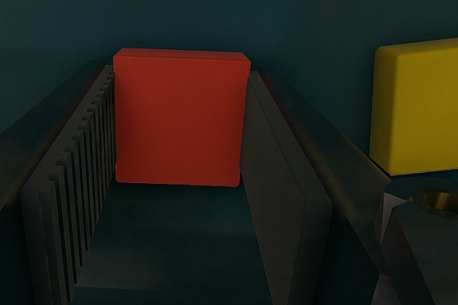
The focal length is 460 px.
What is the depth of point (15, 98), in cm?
11.4
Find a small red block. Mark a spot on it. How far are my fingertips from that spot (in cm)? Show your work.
Where the fingertips would meet: pixel (180, 111), depth ≈ 10.9 cm
Small red block: pixel (195, 114), depth ≈ 10.2 cm
Ahead = object depth − fingertip depth = 10.2 − 10.9 = -0.7 cm
Right of the fingertips ≈ 0.3 cm
Down from the fingertips ≈ 0.2 cm
Total distance = √(ahead² + right² + down²) = √((-0.7)² + 0.3² + 0.2²) = 0.8 cm
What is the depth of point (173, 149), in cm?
10.6
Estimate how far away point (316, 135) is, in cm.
6.7
